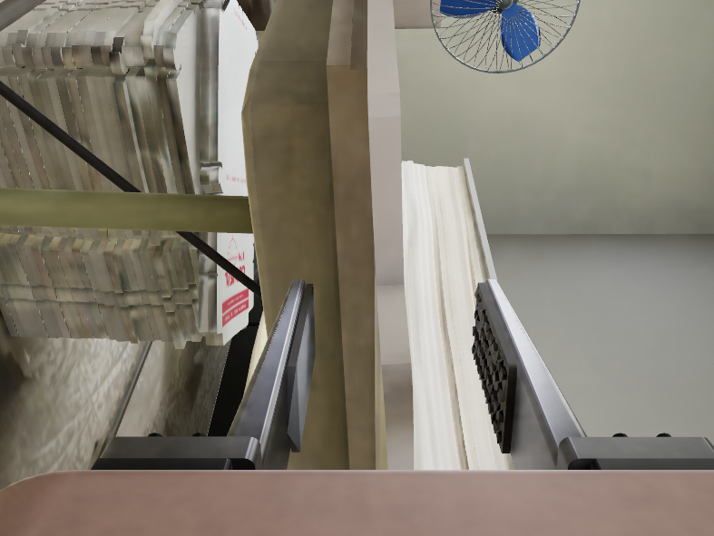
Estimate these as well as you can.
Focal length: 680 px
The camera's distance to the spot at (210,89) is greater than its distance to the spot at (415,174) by 15 cm.
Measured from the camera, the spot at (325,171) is 30 cm away.
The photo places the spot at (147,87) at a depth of 105 cm.
